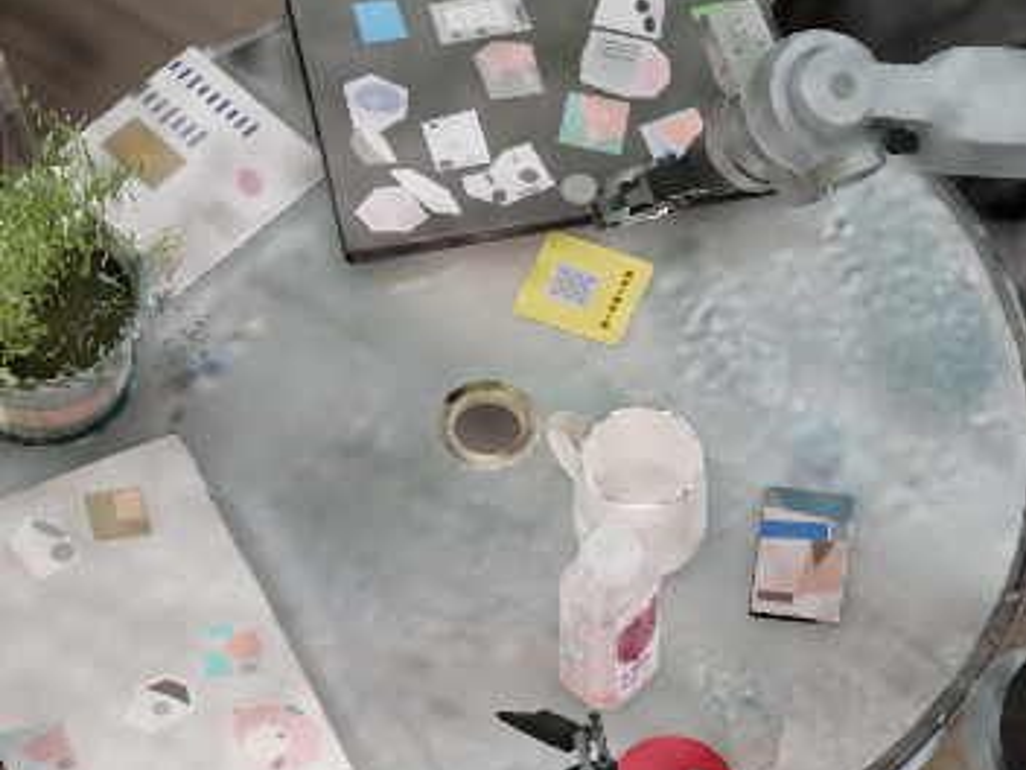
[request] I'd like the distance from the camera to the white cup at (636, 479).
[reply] Around 471 cm.
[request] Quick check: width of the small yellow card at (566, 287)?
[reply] Around 8 cm.
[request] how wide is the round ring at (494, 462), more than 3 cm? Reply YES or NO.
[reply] YES.
